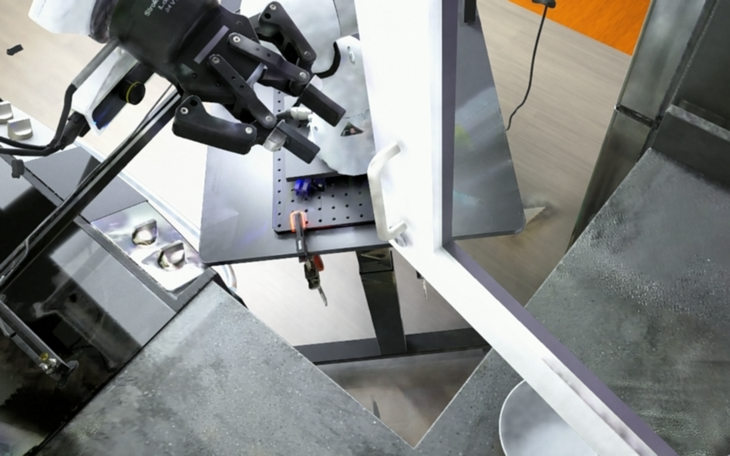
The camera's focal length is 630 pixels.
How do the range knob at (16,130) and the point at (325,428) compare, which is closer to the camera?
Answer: It looks like the point at (325,428) is nearer.
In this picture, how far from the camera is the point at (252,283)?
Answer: I'd estimate 82.3 in.
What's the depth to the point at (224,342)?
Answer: Estimated at 41.6 in.
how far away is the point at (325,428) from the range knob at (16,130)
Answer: Just about 36.8 in.
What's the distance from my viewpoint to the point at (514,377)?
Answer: 38.4 in, roughly.
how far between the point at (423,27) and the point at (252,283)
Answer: Roughly 72.6 in in a straight line.
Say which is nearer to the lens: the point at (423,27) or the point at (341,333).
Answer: The point at (423,27).
